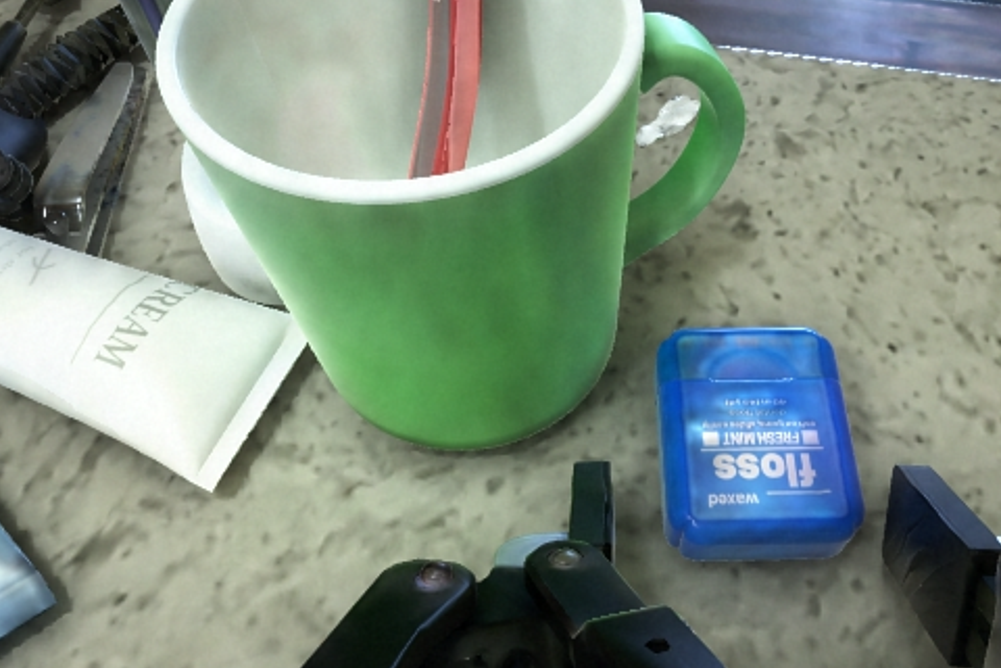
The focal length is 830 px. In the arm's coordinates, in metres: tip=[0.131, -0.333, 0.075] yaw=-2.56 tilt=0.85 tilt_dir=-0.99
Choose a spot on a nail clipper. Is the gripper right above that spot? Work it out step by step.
Nail clipper: pixel (84, 201)
Spot straight below the gripper: (737, 520)
Gap right in the image: about -0.162 m
Gap up in the image: about 0.081 m
Image right, in the arm's axes = (cos(yaw), sin(yaw)) = (cos(-2.56), sin(-2.56)) = (-0.836, -0.549)
Image up, in the arm's axes = (-sin(yaw), cos(yaw)) = (0.549, -0.836)
Move = gap right * image right + gap up * image up = -0.162 * (-0.836, -0.549) + 0.081 * (0.549, -0.836) = (0.180, 0.021) m
Goal = tip + move = (0.131, -0.333) + (0.180, 0.021) = (0.311, -0.312) m
Distance to move = sqrt(0.180^2 + 0.021^2) = 0.181 m
Lined up (within 0.02 m)? 0.181 >= 0.02, so no
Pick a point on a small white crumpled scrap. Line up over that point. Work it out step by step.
Small white crumpled scrap: pixel (682, 115)
Spot straight below the gripper: (737, 520)
Gap right in the image: about -0.007 m
Gap up in the image: about 0.126 m
Image right, in the arm's axes = (cos(yaw), sin(yaw)) = (cos(-2.56), sin(-2.56)) = (-0.836, -0.549)
Image up, in the arm's axes = (-sin(yaw), cos(yaw)) = (0.549, -0.836)
Move = gap right * image right + gap up * image up = -0.007 * (-0.836, -0.549) + 0.126 * (0.549, -0.836) = (0.075, -0.101) m
Goal = tip + move = (0.131, -0.333) + (0.075, -0.101) = (0.206, -0.434) m
Distance to move = sqrt(0.075^2 + (-0.101)^2) = 0.126 m
Lined up before the move (within 0.02 m)? 0.126 >= 0.02, so no
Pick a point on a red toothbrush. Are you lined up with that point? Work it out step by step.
Red toothbrush: pixel (443, 122)
Spot straight below the gripper: (737, 520)
Gap right in the image: about -0.060 m
Gap up in the image: about 0.055 m
Image right, in the arm's axes = (cos(yaw), sin(yaw)) = (cos(-2.56), sin(-2.56)) = (-0.836, -0.549)
Image up, in the arm's axes = (-sin(yaw), cos(yaw)) = (0.549, -0.836)
Move = gap right * image right + gap up * image up = -0.060 * (-0.836, -0.549) + 0.055 * (0.549, -0.836) = (0.080, -0.013) m
Goal = tip + move = (0.131, -0.333) + (0.080, -0.013) = (0.211, -0.346) m
Distance to move = sqrt(0.080^2 + (-0.013)^2) = 0.081 m
Lined up (within 0.02 m)? 0.081 >= 0.02, so no
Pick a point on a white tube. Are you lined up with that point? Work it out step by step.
White tube: pixel (228, 368)
Spot straight below the gripper: (737, 520)
Gap right in the image: about -0.113 m
Gap up in the image: about 0.030 m
Image right, in the arm's axes = (cos(yaw), sin(yaw)) = (cos(-2.56), sin(-2.56)) = (-0.836, -0.549)
Image up, in the arm's axes = (-sin(yaw), cos(yaw)) = (0.549, -0.836)
Move = gap right * image right + gap up * image up = -0.113 * (-0.836, -0.549) + 0.030 * (0.549, -0.836) = (0.111, 0.037) m
Goal = tip + move = (0.131, -0.333) + (0.111, 0.037) = (0.242, -0.296) m
Distance to move = sqrt(0.111^2 + 0.037^2) = 0.117 m
Lined up (within 0.02 m)? 0.117 >= 0.02, so no
